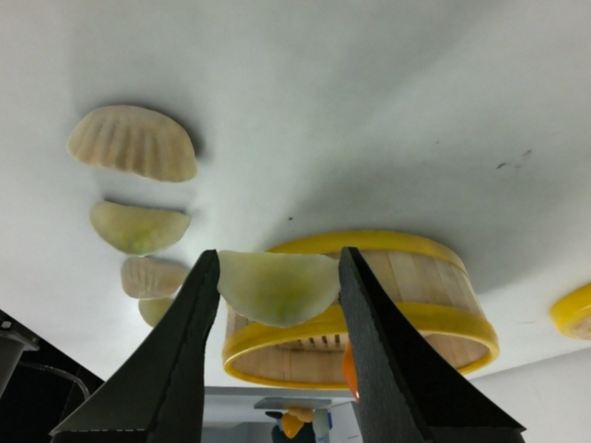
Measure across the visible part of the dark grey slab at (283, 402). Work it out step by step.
True size ≈ 25.2 cm
Endpoints: (256, 402), (327, 404)
Size in the image = √((327 - 256)² + (404 - 402)²) = 71 px
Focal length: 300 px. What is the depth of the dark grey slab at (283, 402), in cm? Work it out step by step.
Depth = focal length · true size / size in the image = 300 · 25.2 / 71 = 106.5 cm
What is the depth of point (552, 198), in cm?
18.2
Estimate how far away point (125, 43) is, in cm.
11.2
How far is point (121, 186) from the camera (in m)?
0.17
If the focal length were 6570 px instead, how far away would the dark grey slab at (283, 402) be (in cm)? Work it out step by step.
Depth = focal length · true size / size in the image = 6570 · 25.2 / 71 = 2331.9 cm
